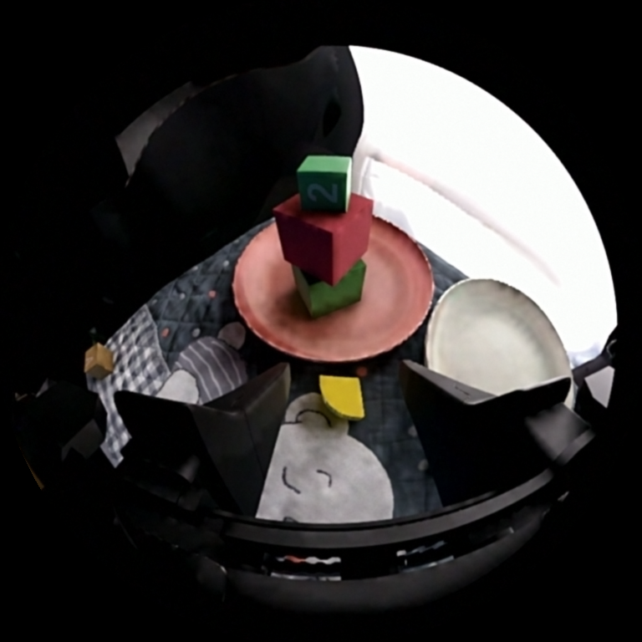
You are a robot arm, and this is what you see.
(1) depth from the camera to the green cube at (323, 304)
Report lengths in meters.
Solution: 0.191
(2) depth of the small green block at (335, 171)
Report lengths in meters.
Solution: 0.105
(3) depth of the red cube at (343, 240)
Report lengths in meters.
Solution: 0.134
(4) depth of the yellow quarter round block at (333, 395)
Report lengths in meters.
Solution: 0.149
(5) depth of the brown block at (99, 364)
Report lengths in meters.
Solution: 0.167
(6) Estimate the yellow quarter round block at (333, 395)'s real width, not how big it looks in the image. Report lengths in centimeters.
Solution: 2.6
